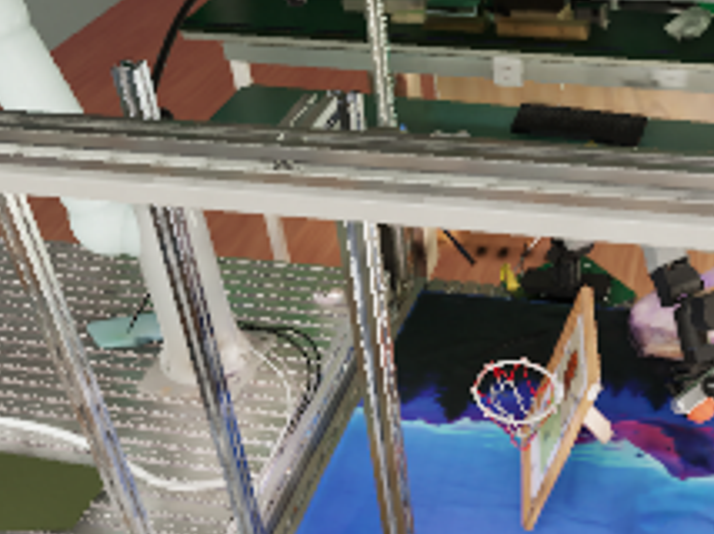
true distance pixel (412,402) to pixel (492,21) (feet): 4.2
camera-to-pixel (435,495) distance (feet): 6.0
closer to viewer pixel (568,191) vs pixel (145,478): pixel (568,191)
